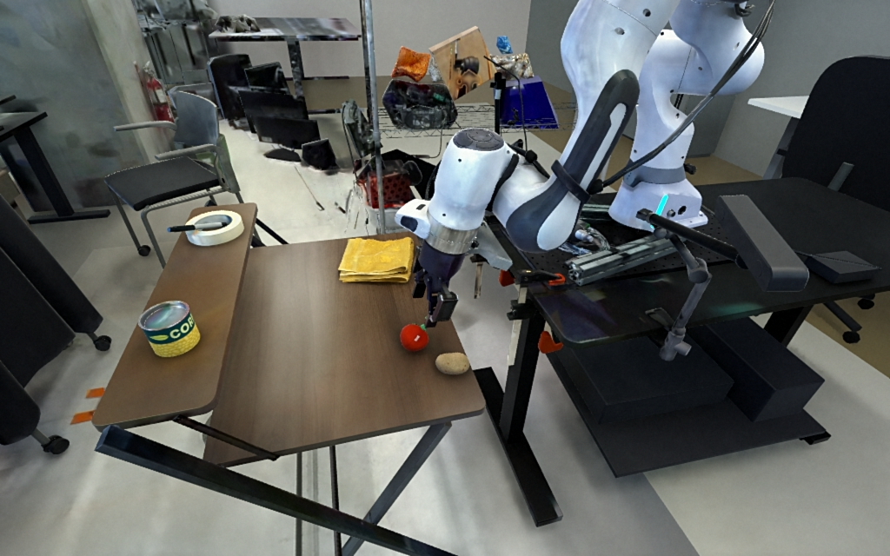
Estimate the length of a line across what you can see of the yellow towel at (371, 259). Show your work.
True size ≈ 17.5 cm
Endpoints: (342, 259), (412, 259)
Size in pixels = 412 - 342 = 70 px
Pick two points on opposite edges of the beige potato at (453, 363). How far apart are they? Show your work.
True size ≈ 6.1 cm
Endpoints: (435, 363), (469, 363)
Size in pixels = 469 - 435 = 34 px
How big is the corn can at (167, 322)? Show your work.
True size ≈ 8.5 cm
Endpoints: (158, 304), (182, 353)
Size in pixels = √((182 - 158)² + (353 - 304)²) = 55 px
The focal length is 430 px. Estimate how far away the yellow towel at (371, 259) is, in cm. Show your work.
Distance = focal length · true size / size in pixels = 430 · 17.5 / 70 = 107.5 cm
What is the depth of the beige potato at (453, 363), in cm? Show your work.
Distance = focal length · true size / size in pixels = 430 · 6.1 / 34 = 77.1 cm
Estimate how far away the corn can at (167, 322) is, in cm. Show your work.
Distance = focal length · true size / size in pixels = 430 · 8.5 / 55 = 66.5 cm
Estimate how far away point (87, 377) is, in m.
1.661
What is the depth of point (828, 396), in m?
1.662
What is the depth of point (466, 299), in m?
2.119
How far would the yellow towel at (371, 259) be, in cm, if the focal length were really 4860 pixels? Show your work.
Distance = focal length · true size / size in pixels = 4860 · 17.5 / 70 = 1215.0 cm
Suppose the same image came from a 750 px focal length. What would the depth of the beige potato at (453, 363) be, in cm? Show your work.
Distance = focal length · true size / size in pixels = 750 · 6.1 / 34 = 134.6 cm
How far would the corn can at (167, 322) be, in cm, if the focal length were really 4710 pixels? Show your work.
Distance = focal length · true size / size in pixels = 4710 · 8.5 / 55 = 727.9 cm
